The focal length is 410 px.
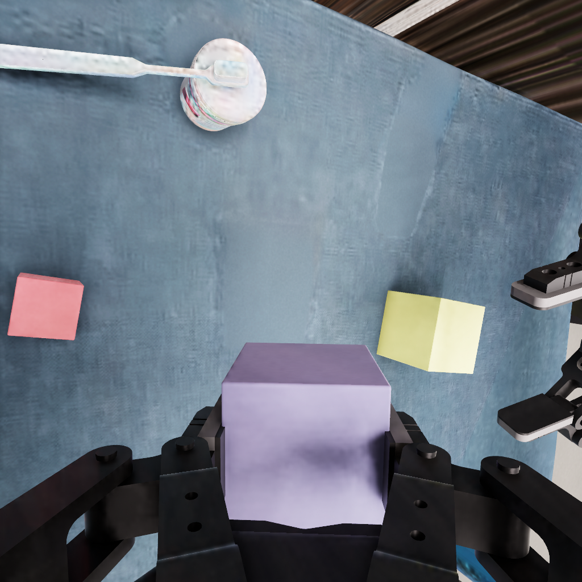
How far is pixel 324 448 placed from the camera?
122 millimetres

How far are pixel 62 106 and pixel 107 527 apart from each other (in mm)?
270

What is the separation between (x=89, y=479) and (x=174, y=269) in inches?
9.40

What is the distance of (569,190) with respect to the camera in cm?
61.2

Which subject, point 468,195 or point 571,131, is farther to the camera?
point 571,131

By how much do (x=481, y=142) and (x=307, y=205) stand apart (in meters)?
0.266

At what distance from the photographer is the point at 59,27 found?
0.265m

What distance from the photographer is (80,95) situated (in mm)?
274

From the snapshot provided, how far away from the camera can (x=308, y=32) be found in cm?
35.8

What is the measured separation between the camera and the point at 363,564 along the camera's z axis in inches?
2.77

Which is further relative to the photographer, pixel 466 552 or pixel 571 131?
pixel 571 131

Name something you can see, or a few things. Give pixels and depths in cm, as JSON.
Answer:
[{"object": "pinkish-red cube", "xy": [42, 310], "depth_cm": 24.6}, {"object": "yellow cube", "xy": [453, 348], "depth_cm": 39.7}]

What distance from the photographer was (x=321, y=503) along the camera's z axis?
0.406ft

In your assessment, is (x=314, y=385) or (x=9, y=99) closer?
(x=314, y=385)

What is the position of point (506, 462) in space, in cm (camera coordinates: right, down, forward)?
(5.2, 4.2, 9.9)

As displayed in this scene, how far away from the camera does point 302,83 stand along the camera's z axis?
36.1 centimetres

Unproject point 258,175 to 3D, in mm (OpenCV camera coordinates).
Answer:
(-28, -98, 348)

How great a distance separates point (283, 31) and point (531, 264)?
0.456 meters
